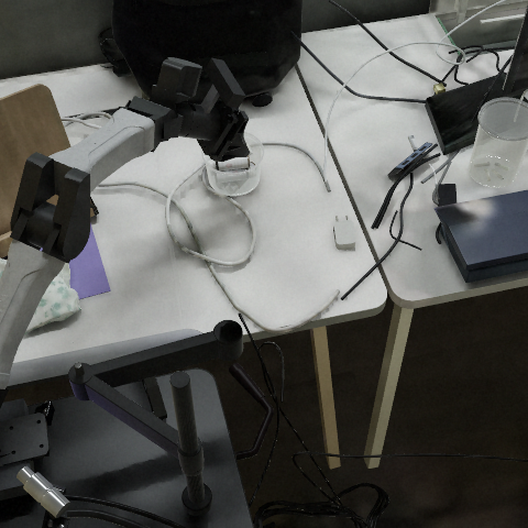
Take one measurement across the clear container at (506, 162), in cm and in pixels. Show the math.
Actual size ≈ 9.2 cm
Opposite edges: (472, 152), (521, 164)
Size in the image = √((521 - 472)² + (164 - 152)²) = 50 px
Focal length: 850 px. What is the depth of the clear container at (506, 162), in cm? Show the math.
Distance = focal length · actual size / size in the image = 850 · 9.2 / 50 = 156.4 cm
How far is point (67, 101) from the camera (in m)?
1.79
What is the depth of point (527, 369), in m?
2.21
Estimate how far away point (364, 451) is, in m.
2.05
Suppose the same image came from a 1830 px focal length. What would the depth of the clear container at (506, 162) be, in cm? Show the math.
Distance = focal length · actual size / size in the image = 1830 · 9.2 / 50 = 336.7 cm
